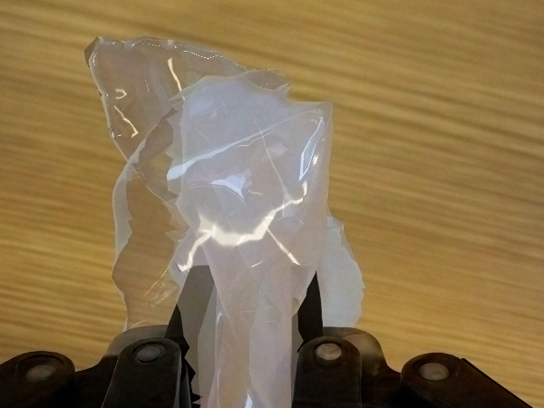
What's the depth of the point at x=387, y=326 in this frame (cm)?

21.8

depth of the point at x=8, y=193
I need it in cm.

20.5

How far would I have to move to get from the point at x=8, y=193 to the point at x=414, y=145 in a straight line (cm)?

13.2

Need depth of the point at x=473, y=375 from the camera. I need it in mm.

106

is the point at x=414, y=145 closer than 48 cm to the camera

Yes.

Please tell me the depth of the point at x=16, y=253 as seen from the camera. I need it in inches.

8.4

